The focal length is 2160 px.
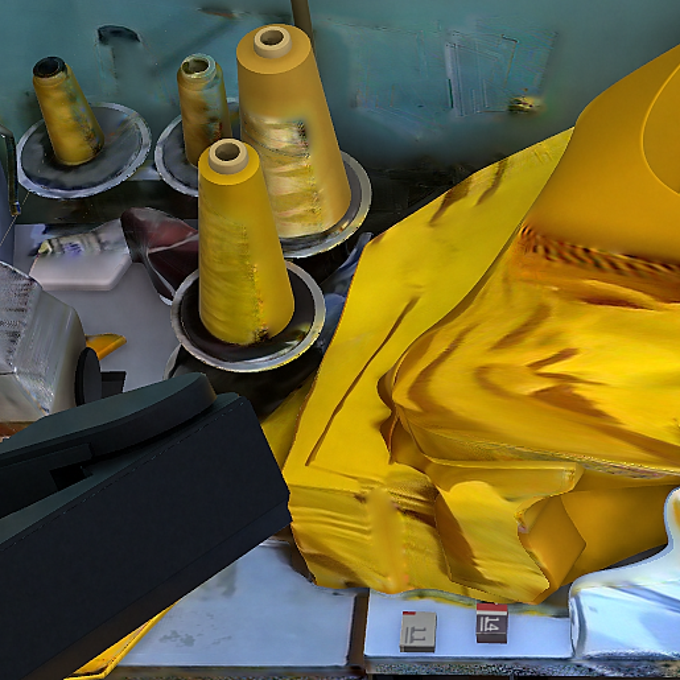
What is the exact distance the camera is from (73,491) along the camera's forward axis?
118.1 centimetres

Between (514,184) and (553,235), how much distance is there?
16.5 cm

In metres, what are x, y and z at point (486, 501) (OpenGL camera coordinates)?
(0.105, -0.115, -1.546)

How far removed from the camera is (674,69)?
1.675m

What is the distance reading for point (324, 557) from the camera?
1.645m

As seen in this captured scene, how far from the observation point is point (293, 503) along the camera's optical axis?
161.0 centimetres

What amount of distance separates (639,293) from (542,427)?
13.3 cm

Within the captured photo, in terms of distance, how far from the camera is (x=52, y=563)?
3.732 feet

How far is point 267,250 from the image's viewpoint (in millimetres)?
1593

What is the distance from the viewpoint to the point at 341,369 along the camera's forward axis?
1.661 metres

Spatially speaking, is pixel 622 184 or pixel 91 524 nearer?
pixel 91 524

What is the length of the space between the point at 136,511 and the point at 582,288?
0.536 meters

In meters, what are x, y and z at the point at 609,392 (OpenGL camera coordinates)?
(0.194, -0.038, -1.556)

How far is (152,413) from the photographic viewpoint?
121.8 centimetres

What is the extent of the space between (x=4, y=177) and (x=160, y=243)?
21.2 cm

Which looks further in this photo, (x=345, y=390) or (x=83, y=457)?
(x=345, y=390)

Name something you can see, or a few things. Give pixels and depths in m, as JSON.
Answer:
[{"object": "yellow thread cone", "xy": [276, 124], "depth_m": 1.649}, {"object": "thread stand", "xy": [170, 168], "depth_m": 1.852}]

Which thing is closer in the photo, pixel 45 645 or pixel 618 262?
pixel 45 645
